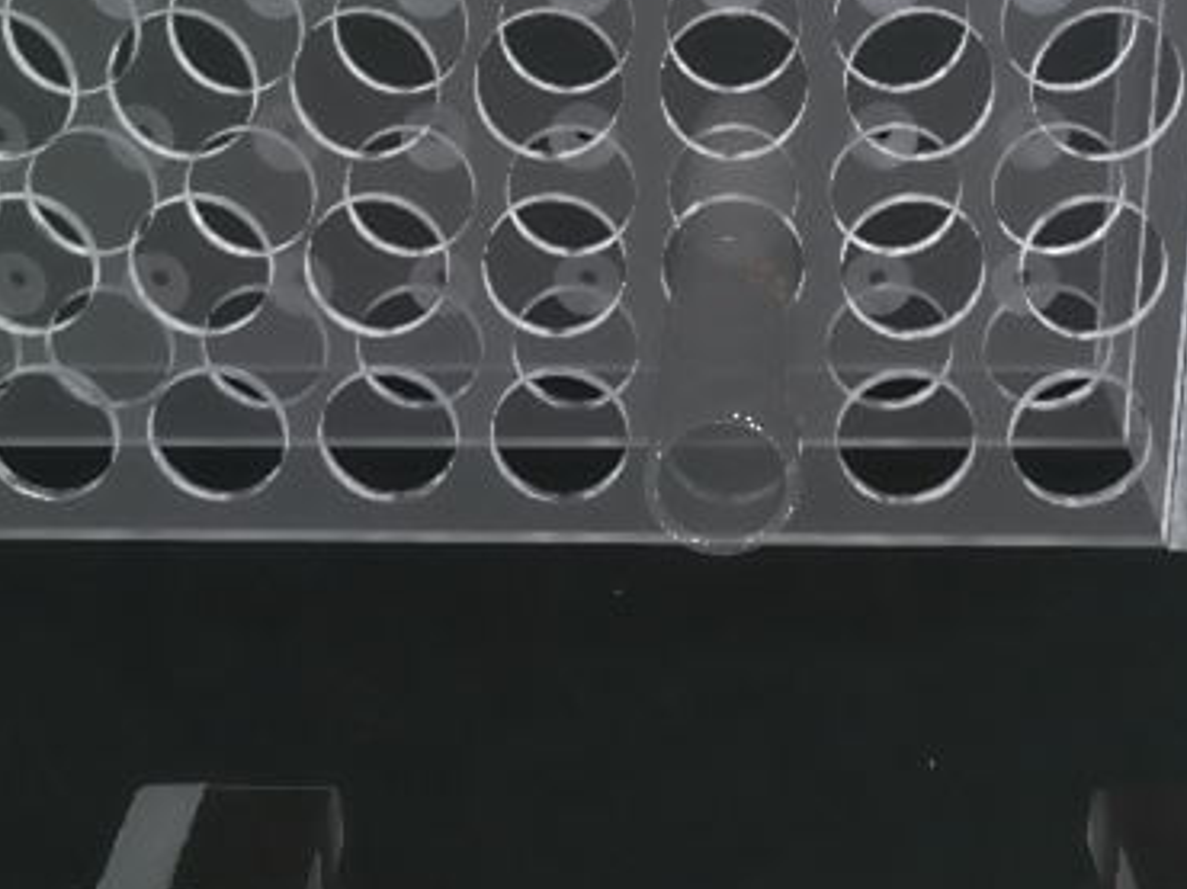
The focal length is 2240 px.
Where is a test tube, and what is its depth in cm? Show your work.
Pixel: (720, 502)
Edges: (658, 375), (794, 375)
Span in the image = 794 − 658 = 136 px
Actual span ≈ 1.5 cm
Depth = focal length × actual span ÷ span in the image = 2240 × 1.5 ÷ 136 = 24.7 cm
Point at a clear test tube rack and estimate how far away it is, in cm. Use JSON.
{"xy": [203, 178], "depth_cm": 29.7}
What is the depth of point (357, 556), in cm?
40.1
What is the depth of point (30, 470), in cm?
39.6
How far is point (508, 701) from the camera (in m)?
0.413
